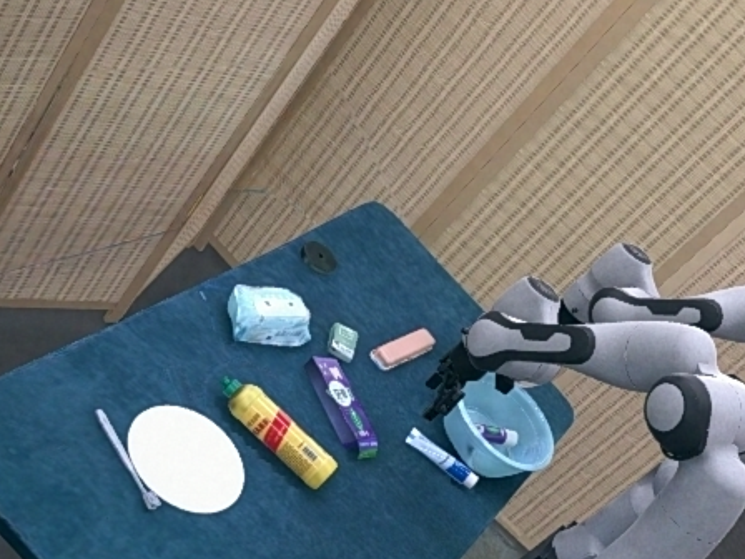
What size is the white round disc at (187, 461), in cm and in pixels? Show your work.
Actual size ≈ 20.4 cm
Endpoints: (140, 414), (230, 504)
Apparent size = √((230 - 140)² + (504 - 414)²) = 127 px
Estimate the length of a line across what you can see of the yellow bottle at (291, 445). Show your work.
Actual size ≈ 21.6 cm
Endpoints: (235, 391), (327, 479)
Apparent size = √((327 - 235)² + (479 - 391)²) = 127 px
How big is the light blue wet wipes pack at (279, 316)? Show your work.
Actual size ≈ 15.2 cm
Endpoints: (228, 312), (309, 319)
Apparent size = √((309 - 228)² + (319 - 312)²) = 81 px
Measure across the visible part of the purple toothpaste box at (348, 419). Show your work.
Actual size ≈ 21.8 cm
Endpoints: (318, 357), (367, 457)
Apparent size = √((367 - 318)² + (457 - 357)²) = 111 px
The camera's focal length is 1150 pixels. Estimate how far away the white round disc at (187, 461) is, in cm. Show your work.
Depth = focal length × actual size / apparent size = 1150 × 20.4 / 127 = 184.7 cm
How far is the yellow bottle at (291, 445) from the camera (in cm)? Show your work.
Depth = focal length × actual size / apparent size = 1150 × 21.6 / 127 = 195.6 cm
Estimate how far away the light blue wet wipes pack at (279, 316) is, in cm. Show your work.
Depth = focal length × actual size / apparent size = 1150 × 15.2 / 81 = 215.8 cm
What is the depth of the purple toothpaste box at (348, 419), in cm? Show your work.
Depth = focal length × actual size / apparent size = 1150 × 21.8 / 111 = 225.9 cm
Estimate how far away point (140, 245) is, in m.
2.814
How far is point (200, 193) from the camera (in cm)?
275.9
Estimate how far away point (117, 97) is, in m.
2.366
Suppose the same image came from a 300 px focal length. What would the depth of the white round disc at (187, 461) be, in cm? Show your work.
Depth = focal length × actual size / apparent size = 300 × 20.4 / 127 = 48.2 cm
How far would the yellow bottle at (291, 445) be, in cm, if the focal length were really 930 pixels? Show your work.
Depth = focal length × actual size / apparent size = 930 × 21.6 / 127 = 158.2 cm
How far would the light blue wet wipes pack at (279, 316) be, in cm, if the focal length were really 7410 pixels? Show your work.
Depth = focal length × actual size / apparent size = 7410 × 15.2 / 81 = 1390.5 cm
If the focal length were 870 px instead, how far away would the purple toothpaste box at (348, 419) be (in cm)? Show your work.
Depth = focal length × actual size / apparent size = 870 × 21.8 / 111 = 170.9 cm
